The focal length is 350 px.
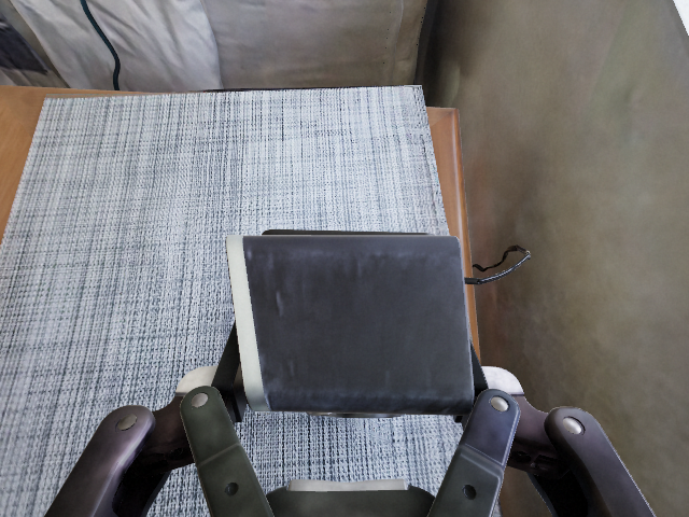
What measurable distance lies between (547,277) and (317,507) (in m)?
0.283

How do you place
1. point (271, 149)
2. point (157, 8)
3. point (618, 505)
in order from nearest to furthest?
1. point (618, 505)
2. point (271, 149)
3. point (157, 8)

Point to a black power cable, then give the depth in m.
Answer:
(516, 248), 0.220 m

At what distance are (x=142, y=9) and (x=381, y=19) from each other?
1.012 ft

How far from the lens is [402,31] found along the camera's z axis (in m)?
0.516

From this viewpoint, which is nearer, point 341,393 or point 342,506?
point 342,506

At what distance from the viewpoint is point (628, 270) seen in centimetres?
21.3

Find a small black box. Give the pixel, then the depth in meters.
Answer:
[404,339], 0.110 meters

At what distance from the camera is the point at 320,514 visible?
0.082 metres

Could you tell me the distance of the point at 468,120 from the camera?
53.4cm

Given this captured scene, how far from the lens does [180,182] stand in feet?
0.913

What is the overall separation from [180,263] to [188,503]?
150 mm

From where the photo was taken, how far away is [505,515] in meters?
0.345

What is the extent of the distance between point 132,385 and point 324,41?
481 mm

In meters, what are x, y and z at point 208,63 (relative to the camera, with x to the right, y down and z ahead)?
(-0.199, -0.285, 0.512)

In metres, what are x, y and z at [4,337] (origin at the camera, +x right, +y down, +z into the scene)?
(-0.225, 0.052, 0.233)

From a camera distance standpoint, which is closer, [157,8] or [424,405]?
[424,405]

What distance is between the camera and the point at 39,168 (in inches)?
11.02

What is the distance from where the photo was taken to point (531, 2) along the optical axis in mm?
357
